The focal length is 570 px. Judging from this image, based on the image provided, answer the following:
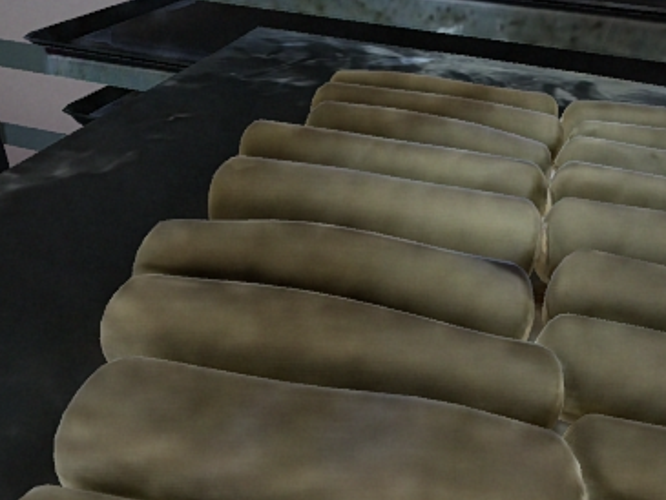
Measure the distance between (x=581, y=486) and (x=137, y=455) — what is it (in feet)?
0.232

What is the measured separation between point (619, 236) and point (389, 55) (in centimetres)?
22.3

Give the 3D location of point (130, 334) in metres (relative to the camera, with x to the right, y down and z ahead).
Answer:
(-0.042, 0.017, 0.117)

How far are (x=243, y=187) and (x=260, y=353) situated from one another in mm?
56

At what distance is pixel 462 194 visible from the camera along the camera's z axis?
0.511ft

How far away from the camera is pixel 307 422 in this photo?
0.094 meters

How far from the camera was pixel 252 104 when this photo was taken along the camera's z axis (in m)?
0.265

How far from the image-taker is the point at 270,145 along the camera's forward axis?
17.8cm

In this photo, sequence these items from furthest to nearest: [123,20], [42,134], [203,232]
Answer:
[123,20], [42,134], [203,232]

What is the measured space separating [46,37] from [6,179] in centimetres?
38.4

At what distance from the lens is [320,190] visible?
6.01 inches

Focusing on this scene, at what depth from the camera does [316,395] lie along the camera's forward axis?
0.328 ft

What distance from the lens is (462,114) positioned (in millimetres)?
213

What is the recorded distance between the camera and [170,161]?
0.705 feet

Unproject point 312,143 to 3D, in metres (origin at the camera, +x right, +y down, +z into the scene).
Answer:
(-0.006, -0.033, 0.176)

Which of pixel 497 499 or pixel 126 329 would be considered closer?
pixel 497 499

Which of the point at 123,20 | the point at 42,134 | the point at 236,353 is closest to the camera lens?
the point at 236,353

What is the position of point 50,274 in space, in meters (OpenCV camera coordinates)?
(-0.079, 0.007, 0.158)

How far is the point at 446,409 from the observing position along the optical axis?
98mm

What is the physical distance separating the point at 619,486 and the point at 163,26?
1.986 feet

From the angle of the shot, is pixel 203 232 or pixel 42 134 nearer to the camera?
pixel 203 232

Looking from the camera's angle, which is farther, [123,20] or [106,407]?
[123,20]

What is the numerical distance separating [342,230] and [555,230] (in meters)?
0.061
